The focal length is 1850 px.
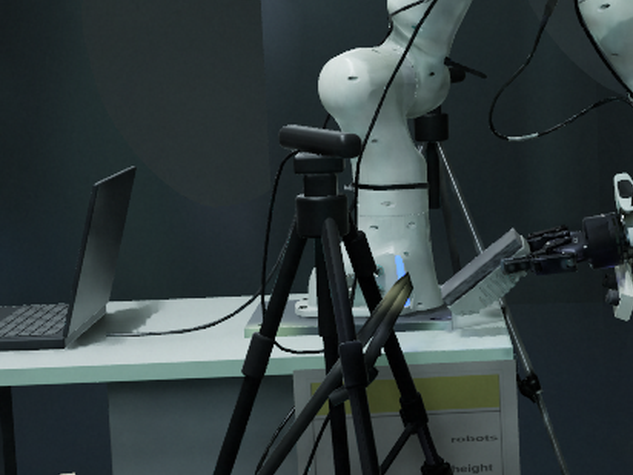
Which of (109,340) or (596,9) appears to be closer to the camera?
(596,9)

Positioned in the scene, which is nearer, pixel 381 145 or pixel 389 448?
pixel 389 448

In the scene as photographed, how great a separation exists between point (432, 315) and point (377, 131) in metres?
0.28

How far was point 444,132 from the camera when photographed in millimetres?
3377

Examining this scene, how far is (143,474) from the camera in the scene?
2609 millimetres

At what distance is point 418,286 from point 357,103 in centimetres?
29.2

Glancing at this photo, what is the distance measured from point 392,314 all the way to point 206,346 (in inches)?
17.57

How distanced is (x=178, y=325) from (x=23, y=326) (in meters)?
0.23

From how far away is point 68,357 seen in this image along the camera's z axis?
101.89 inches

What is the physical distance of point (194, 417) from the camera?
2.60 metres

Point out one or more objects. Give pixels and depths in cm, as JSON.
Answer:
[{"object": "grey eraser", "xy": [473, 285], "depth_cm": 256.7}]

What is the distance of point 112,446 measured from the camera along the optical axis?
2607 mm

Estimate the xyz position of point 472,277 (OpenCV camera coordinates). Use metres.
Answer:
(0.216, 0.055, 2.564)

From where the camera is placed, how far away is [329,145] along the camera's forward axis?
219.1cm

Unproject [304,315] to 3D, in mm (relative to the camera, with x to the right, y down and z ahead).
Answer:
(-17, 115, 2730)

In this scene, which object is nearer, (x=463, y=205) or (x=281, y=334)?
(x=281, y=334)

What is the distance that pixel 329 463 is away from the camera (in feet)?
8.23

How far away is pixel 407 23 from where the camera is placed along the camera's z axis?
2.65 metres
